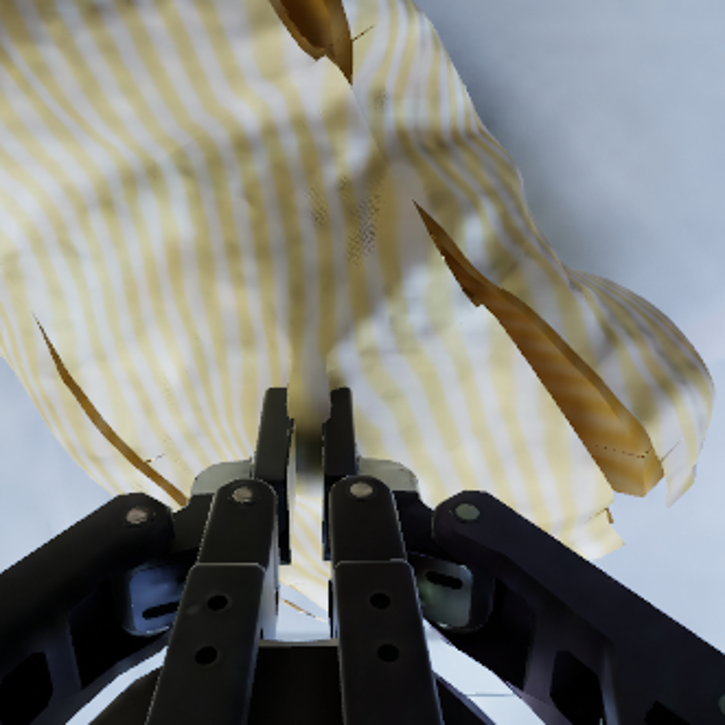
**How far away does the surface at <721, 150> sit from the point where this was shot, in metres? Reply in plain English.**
The surface at <721, 150> has a depth from the camera of 0.28 meters.

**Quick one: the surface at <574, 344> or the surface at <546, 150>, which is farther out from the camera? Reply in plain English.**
Of the surface at <546, 150> and the surface at <574, 344>, the camera is farther from the surface at <546, 150>.

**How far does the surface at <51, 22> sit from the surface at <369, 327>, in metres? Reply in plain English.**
Measured point to point, the surface at <369, 327> and the surface at <51, 22> are 0.10 meters apart.

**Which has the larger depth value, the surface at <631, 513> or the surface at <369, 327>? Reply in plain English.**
Of the surface at <631, 513> and the surface at <369, 327>, the more distant from the viewpoint is the surface at <631, 513>.

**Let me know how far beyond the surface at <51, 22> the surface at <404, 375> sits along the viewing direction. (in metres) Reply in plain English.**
Relative to the surface at <51, 22>, the surface at <404, 375> is further back by 0.03 meters.

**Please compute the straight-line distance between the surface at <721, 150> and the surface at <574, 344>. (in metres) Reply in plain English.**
A string stretched from the surface at <721, 150> to the surface at <574, 344> would measure 0.12 meters.

